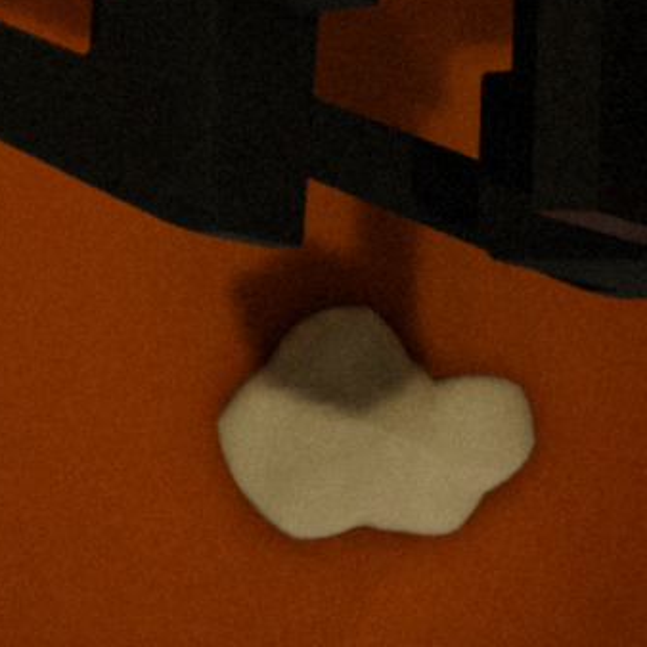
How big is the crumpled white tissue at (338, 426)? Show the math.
Physical size ~ 7.0 cm
Edge pixels: (246, 380), (480, 498)
Size in the image = sqrt((480 - 246)**2 + (498 - 380)**2) = 262 px
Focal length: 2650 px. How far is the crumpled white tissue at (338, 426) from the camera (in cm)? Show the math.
Depth = focal length * physical size / size in the image = 2650 * 7.0 / 262 = 70.8 cm
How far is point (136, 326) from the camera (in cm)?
72.3
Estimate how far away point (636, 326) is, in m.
0.733
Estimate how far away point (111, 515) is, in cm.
71.3
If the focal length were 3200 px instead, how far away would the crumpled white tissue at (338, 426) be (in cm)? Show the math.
Depth = focal length * physical size / size in the image = 3200 * 7.0 / 262 = 85.5 cm
